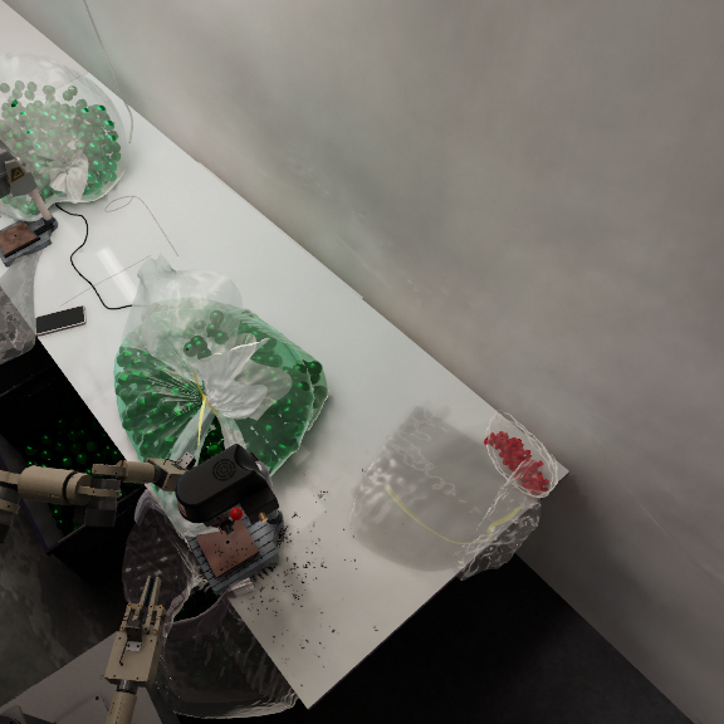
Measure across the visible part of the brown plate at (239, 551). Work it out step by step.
Physical span ~ 10.9 cm
Opposite edges: (206, 557), (249, 536)
Span in the image = sqrt((249 - 206)**2 + (557 - 536)**2) = 48 px
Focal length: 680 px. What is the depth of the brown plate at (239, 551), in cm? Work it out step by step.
Depth = focal length * physical span / span in the image = 680 * 10.9 / 48 = 154.4 cm
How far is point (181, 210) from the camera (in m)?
2.279
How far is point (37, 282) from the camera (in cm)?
216.7
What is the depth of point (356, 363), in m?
1.839
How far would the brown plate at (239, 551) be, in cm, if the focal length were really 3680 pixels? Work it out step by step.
Depth = focal length * physical span / span in the image = 3680 * 10.9 / 48 = 835.7 cm
